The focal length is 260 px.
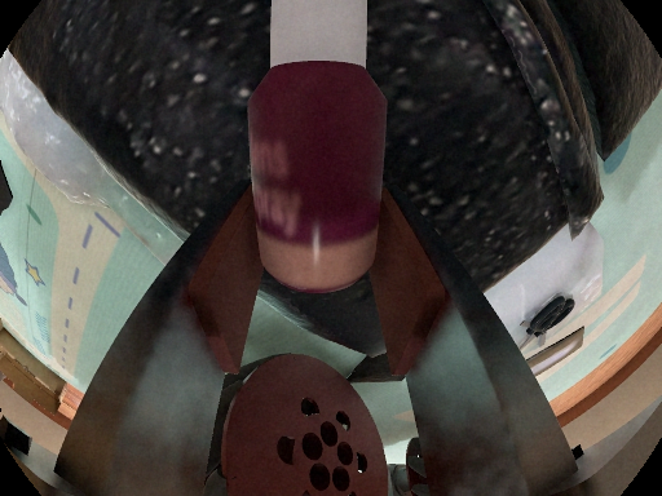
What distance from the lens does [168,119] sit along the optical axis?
0.248 feet

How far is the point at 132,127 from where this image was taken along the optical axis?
0.245ft

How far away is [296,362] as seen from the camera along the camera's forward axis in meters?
0.183

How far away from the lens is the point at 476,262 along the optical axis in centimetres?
12.1

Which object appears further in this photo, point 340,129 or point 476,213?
point 476,213

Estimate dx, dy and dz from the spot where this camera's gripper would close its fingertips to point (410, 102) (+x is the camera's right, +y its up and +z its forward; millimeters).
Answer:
(31, 43, 5)

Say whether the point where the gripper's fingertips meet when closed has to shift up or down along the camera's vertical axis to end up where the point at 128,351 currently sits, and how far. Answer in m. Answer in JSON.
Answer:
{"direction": "down", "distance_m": 0.019}

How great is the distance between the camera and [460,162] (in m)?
0.091

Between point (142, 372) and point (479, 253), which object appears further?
point (479, 253)

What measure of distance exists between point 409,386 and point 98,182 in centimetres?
20.2

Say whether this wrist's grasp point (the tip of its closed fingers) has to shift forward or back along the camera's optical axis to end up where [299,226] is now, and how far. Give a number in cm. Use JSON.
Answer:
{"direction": "back", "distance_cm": 2.4}

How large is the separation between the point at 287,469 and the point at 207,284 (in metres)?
0.147

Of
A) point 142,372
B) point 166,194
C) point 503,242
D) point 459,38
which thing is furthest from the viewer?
point 503,242

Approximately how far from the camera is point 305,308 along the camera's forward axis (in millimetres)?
131

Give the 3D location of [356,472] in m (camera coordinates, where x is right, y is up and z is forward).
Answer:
(0.019, -0.171, 0.148)

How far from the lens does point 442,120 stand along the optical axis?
0.082 metres

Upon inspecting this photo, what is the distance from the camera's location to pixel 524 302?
21.7 cm

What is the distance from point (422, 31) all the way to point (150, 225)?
0.180 metres

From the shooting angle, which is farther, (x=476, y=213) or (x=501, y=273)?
(x=501, y=273)

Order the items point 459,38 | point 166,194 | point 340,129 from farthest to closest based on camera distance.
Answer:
point 166,194 → point 459,38 → point 340,129

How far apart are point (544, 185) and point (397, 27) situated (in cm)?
9.8

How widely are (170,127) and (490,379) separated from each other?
111 mm

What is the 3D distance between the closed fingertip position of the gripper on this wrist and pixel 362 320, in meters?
0.082

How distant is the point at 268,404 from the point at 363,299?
0.089 meters

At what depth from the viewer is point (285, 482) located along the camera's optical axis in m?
0.104

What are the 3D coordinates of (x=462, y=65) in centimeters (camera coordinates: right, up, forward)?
(4.7, 6.5, 6.9)

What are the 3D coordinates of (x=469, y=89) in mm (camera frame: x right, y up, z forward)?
(51, 58, 75)
